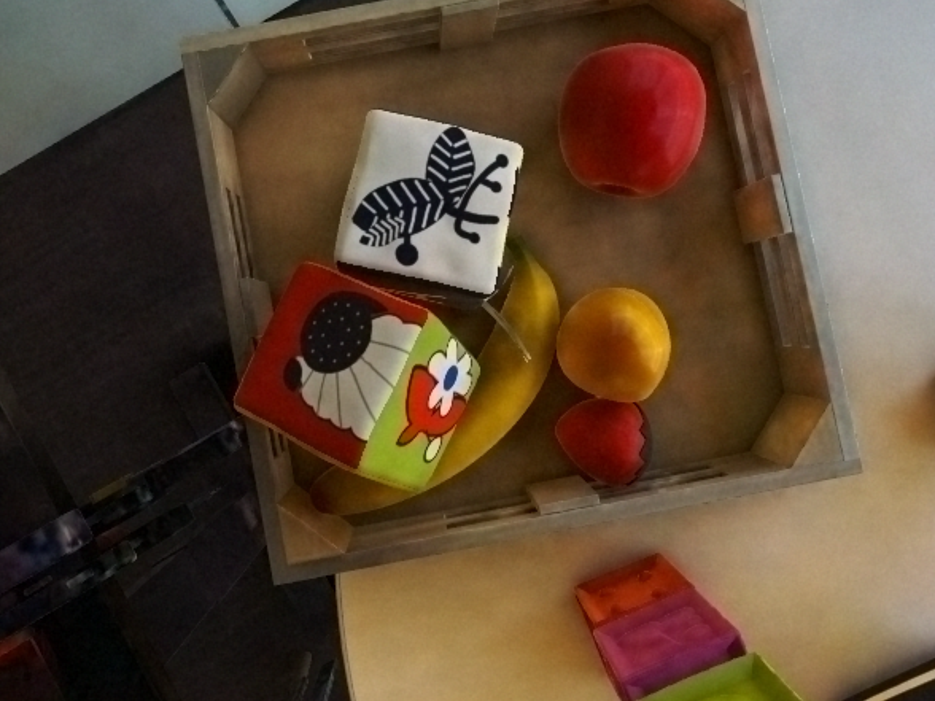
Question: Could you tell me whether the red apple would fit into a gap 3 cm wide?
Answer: no

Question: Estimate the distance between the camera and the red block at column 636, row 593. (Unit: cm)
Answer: The distance from the camera to the red block at column 636, row 593 is 40.1 cm.

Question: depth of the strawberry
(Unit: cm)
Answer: From the viewpoint of this photo, the strawberry is 39.0 cm away.

